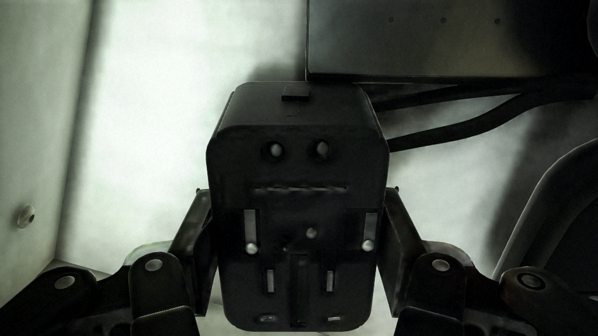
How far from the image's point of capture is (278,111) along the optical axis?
11.5 cm

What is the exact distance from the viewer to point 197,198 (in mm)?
135

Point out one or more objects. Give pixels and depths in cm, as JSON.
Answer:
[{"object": "black travel adapter", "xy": [305, 231], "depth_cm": 12.1}]

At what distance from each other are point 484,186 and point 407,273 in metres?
0.087

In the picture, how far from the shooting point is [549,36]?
0.133 m

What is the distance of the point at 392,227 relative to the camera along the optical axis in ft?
0.389

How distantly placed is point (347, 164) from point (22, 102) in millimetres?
100

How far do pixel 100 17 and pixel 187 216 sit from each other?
0.084 metres

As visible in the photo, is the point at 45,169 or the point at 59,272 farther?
the point at 45,169

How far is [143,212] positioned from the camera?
18.4 cm

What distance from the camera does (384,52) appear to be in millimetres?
135

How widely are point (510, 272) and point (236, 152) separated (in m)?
0.072

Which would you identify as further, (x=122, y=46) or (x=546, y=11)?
(x=122, y=46)

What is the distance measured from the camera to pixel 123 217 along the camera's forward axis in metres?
0.185

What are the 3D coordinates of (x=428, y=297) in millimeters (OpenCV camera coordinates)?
(28, 28, 90)

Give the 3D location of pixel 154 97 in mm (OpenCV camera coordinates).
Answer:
(-56, -28, 164)

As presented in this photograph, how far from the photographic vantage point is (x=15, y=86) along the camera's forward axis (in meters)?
0.121

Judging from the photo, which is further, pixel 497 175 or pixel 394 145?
pixel 497 175
